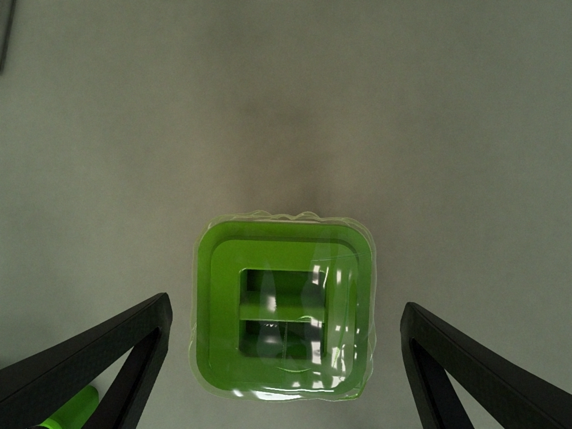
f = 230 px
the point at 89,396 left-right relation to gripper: left
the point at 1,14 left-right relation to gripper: left
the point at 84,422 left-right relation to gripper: left
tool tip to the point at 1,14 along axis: 136 millimetres
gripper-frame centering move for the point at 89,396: left: 149 millimetres, then down: 125 millimetres
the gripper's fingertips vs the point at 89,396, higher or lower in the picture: higher
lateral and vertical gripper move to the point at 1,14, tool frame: left: 205 millimetres, then up: 135 millimetres
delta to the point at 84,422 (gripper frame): left: 146 millimetres, then down: 134 millimetres, then forward: 21 millimetres
